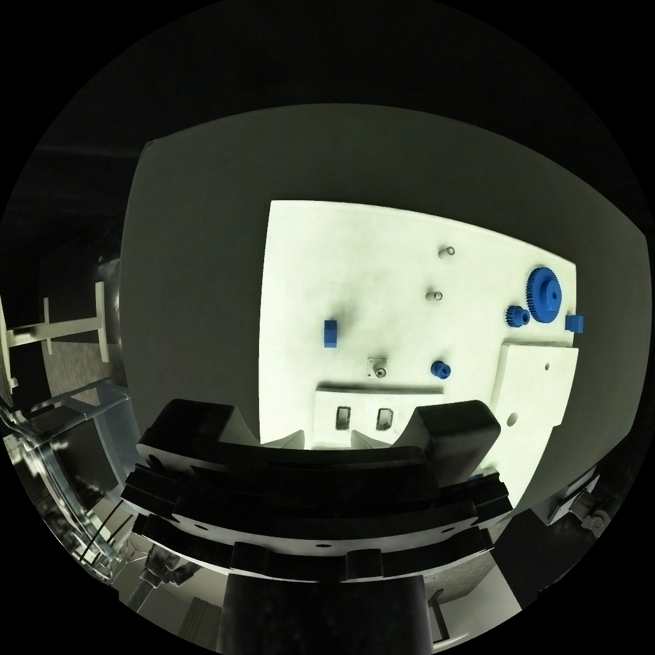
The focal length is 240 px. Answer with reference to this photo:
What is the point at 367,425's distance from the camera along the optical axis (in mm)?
192

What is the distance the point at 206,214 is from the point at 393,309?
198 millimetres

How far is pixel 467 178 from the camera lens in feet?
0.607

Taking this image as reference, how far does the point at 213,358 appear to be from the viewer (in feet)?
0.669

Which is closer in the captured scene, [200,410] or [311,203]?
[200,410]

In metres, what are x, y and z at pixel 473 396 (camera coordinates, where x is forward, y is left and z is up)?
(0.199, -0.145, -0.069)

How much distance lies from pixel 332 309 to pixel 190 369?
0.496 ft

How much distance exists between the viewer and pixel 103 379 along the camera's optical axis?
0.915 metres

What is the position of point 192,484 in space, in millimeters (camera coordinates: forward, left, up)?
(34, 27, -31)

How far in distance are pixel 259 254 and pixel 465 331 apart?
0.654ft

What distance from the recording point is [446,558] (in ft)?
0.083

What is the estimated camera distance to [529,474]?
211mm

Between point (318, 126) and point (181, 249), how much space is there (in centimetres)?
18.8

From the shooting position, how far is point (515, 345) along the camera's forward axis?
18.0cm

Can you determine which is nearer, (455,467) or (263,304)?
(455,467)

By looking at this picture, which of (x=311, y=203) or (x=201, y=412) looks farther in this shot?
(x=311, y=203)

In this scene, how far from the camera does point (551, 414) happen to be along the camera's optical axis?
0.187 meters

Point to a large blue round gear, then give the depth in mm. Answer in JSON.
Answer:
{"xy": [549, 303], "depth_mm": 169}
